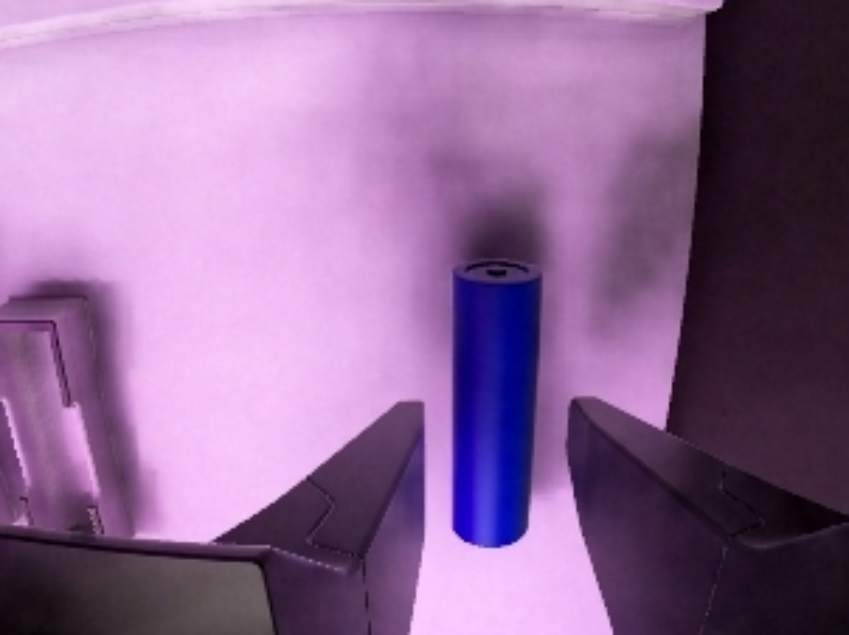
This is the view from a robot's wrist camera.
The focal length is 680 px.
The thin blue rod located at (x=501, y=495) measures 0.5 inches across.
